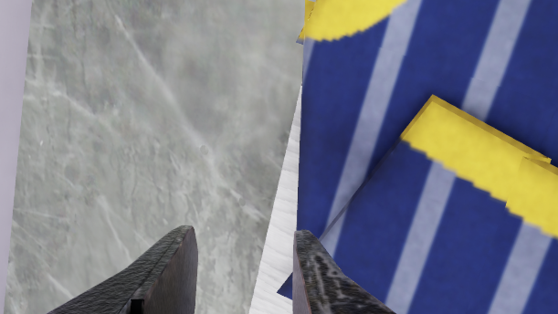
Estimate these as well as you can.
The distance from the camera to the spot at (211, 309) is thirty-five centimetres.
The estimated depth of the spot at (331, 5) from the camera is seventeen centimetres.
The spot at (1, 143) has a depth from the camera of thirty-seven centimetres.
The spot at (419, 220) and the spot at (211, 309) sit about twenty-one centimetres from each other.
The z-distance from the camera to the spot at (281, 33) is twenty-nine centimetres.
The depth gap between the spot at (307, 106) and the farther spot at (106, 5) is fifteen centimetres.
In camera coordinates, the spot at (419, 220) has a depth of seventeen centimetres.
